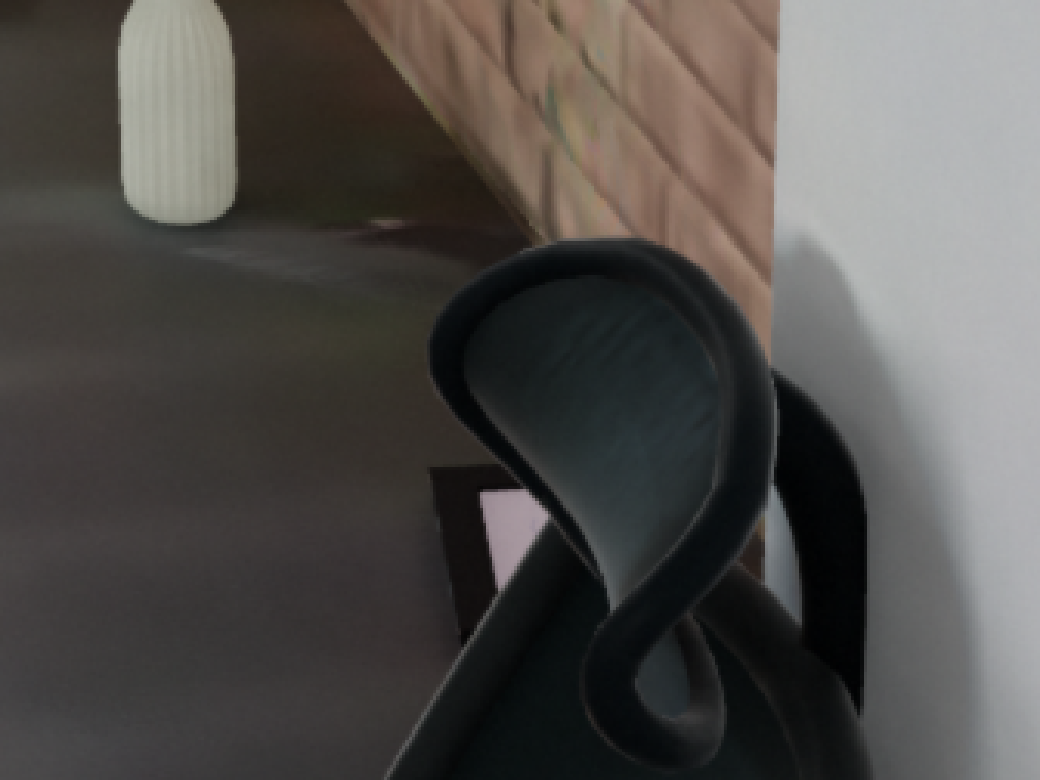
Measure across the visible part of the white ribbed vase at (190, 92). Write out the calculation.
Physical span ≈ 5.9 cm
Opposite edges: (120, 92), (235, 92)
Span in pixels = 235 − 120 = 115 px
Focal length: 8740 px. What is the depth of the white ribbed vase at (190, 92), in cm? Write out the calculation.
Depth = focal length × physical span ÷ span in pixels = 8740 × 5.9 ÷ 115 = 448.4 cm
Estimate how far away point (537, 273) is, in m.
3.54
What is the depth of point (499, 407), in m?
3.53
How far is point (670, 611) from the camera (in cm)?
324.7
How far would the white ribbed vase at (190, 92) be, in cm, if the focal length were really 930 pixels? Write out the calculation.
Depth = focal length × physical span ÷ span in pixels = 930 × 5.9 ÷ 115 = 47.7 cm
